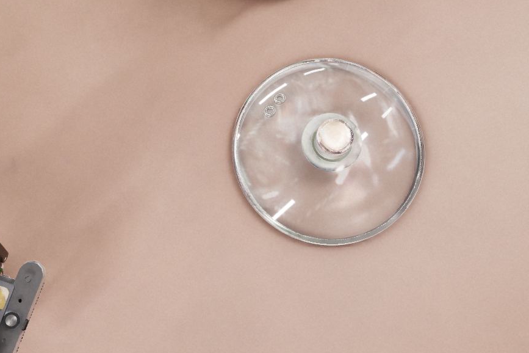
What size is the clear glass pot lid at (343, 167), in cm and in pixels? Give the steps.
Real size ≈ 24.0 cm
Edges: (259, 83), (396, 220)
Apparent size = √((396 − 259)² + (220 − 83)²) = 194 px
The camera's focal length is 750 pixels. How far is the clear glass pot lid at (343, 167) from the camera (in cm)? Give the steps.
Distance = focal length × real size ÷ apparent size = 750 × 24.0 ÷ 194 = 92.8 cm
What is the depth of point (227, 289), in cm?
91.3
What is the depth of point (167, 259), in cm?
92.3
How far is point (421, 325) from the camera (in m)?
0.899
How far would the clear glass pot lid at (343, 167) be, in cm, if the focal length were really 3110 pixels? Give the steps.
Distance = focal length × real size ÷ apparent size = 3110 × 24.0 ÷ 194 = 384.7 cm
